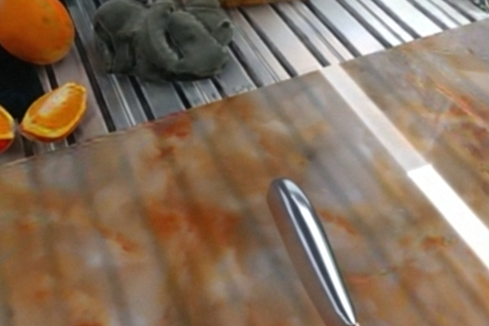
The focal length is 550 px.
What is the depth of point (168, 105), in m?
0.56
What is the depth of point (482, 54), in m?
0.61
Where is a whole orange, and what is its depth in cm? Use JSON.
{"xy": [34, 19], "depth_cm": 56.2}
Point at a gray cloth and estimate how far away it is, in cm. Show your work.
Location: (202, 43)
Endpoints: (97, 44), (233, 34)
Span in the image = sqrt((233 - 97)^2 + (44 - 34)^2) = 136 px
Actual span: about 14.9 cm
Distance from the camera = focal length * actual span / span in the image = 550 * 14.9 / 136 = 60.3 cm
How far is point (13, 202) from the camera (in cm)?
48.0
